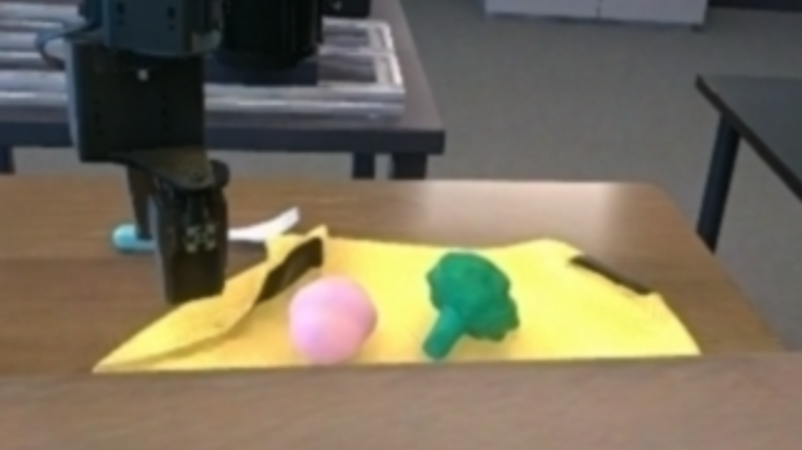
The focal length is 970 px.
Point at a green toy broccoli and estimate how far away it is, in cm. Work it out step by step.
Position in the image: (483, 301)
Opposite edges: (432, 306), (517, 306)
Size in pixels = 517 - 432 = 85 px
Real size: about 4.5 cm
Distance = focal length * real size / size in pixels = 970 * 4.5 / 85 = 51.4 cm
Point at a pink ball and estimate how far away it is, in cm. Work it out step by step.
Position in the image: (338, 318)
Opposite edges: (299, 350), (362, 287)
Size in pixels = sqrt((362 - 299)^2 + (350 - 287)^2) = 89 px
Real size: about 4.1 cm
Distance = focal length * real size / size in pixels = 970 * 4.1 / 89 = 44.7 cm
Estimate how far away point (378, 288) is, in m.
0.542
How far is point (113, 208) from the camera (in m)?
0.593
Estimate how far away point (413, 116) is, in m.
0.769
